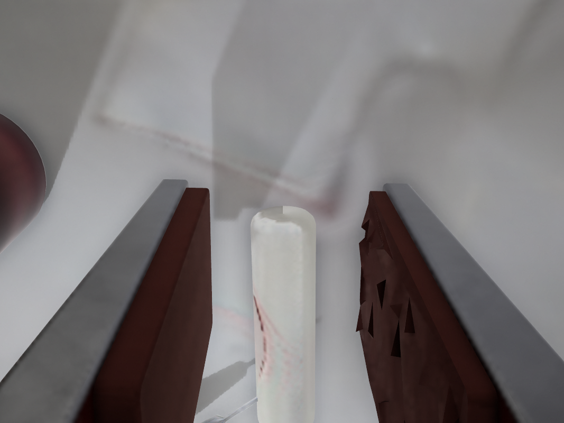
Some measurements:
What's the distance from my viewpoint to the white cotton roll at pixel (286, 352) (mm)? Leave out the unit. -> 89
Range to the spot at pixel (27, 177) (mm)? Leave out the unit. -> 80
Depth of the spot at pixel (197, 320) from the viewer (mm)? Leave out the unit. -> 66
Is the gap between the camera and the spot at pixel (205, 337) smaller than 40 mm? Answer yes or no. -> No
